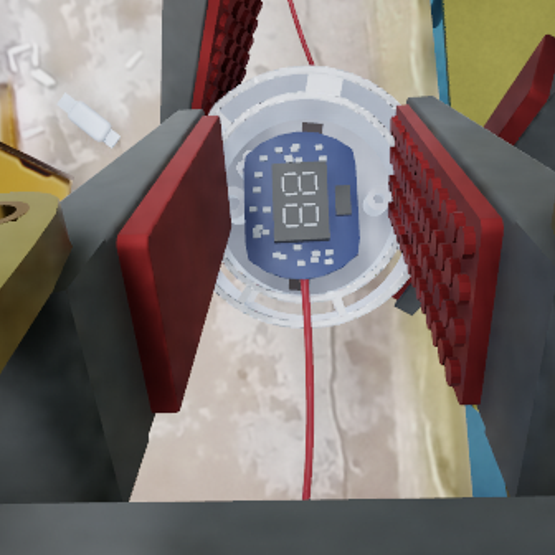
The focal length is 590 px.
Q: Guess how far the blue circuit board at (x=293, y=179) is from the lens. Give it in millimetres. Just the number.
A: 118
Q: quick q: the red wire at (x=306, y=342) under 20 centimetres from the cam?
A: Yes.
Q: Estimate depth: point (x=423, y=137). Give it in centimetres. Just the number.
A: 8.1
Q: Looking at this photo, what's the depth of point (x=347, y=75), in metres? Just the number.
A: 0.119
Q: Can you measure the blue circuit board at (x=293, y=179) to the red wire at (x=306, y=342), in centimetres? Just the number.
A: 3.3
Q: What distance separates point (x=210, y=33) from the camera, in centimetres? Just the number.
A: 10.6
